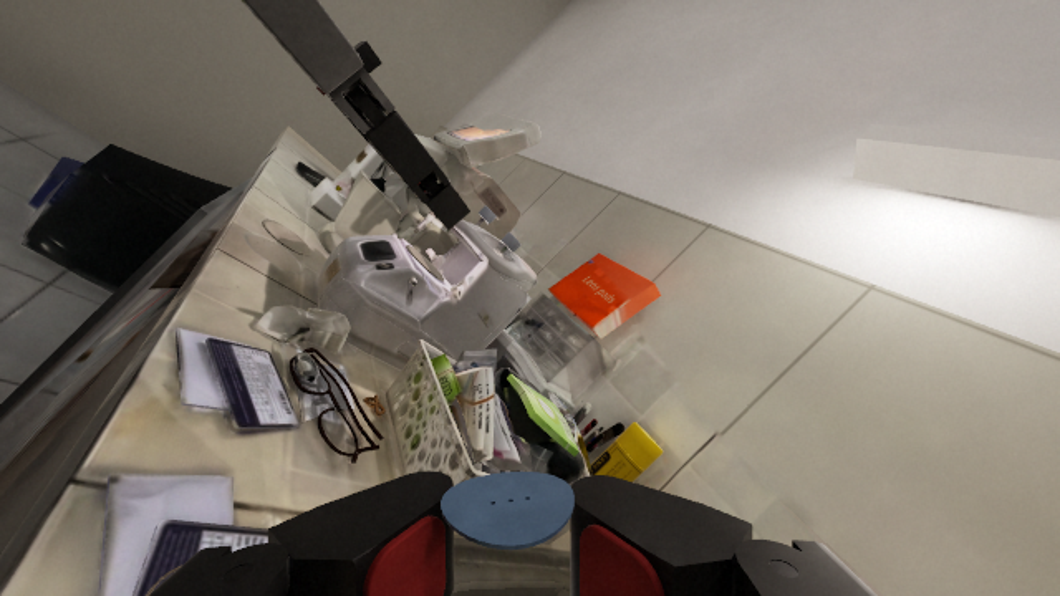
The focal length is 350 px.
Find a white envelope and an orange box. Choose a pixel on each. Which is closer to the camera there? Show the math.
White envelope: pixel (121, 537), depth ≈ 15.9 cm
Orange box: pixel (607, 288), depth ≈ 72.5 cm
Comparison: 15.9 < 72.5
Closer: white envelope
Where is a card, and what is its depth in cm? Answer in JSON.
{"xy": [255, 374], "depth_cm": 28.8}
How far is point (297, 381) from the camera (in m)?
0.32
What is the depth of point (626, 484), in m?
0.13
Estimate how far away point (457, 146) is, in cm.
64.8
